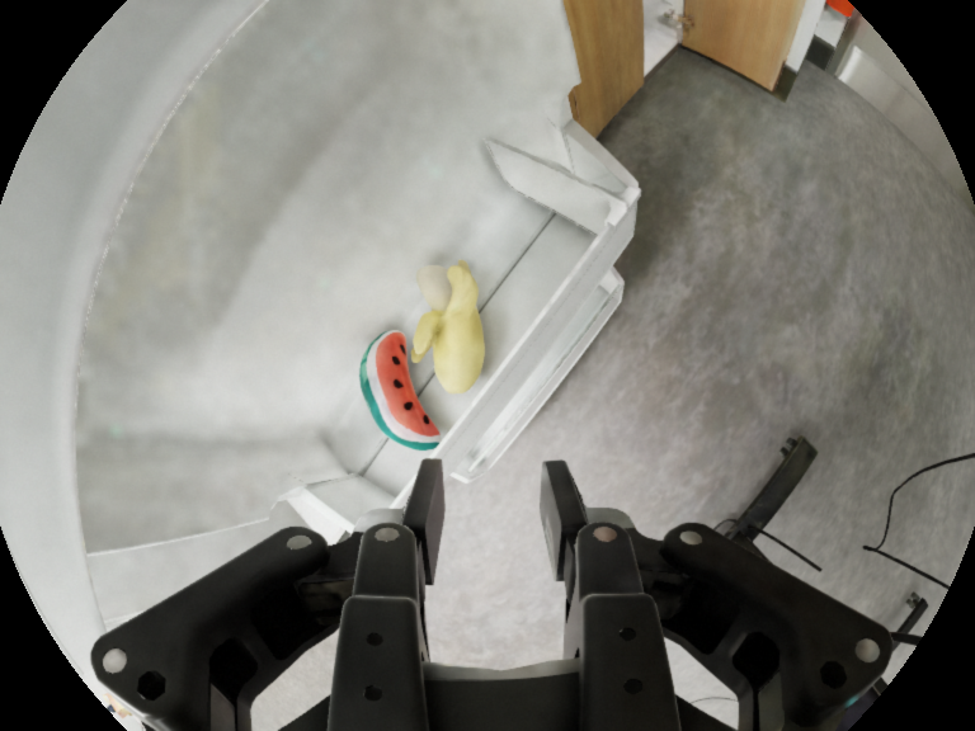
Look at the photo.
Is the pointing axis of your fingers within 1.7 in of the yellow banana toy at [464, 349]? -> yes
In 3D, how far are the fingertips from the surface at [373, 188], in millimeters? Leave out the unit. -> 241
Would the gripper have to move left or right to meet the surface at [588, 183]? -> right
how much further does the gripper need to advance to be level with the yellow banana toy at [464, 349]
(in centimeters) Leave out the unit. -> 20.5
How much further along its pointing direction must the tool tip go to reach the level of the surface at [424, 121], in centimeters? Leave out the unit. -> 16.4
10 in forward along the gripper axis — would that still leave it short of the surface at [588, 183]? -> no
